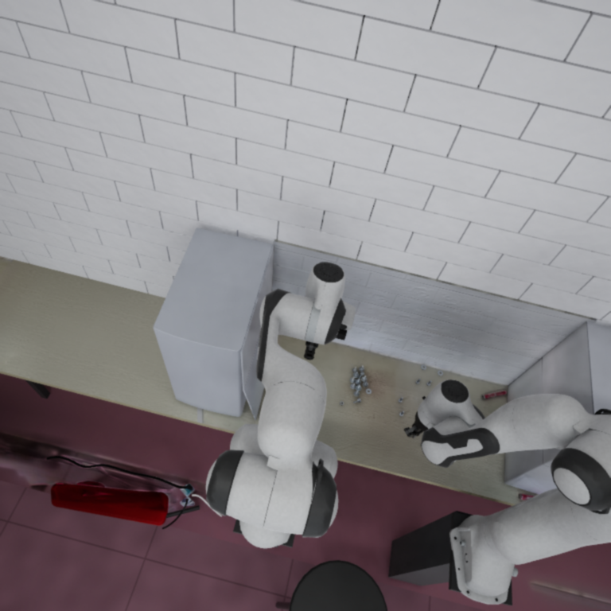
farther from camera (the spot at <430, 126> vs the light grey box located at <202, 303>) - The light grey box located at <202, 303>
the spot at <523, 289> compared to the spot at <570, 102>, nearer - The spot at <570, 102>
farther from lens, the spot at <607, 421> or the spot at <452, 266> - The spot at <452, 266>
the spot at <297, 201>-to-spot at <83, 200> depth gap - 18.3cm
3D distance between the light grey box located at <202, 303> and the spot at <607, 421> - 90.3cm
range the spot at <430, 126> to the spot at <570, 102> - 24.3cm
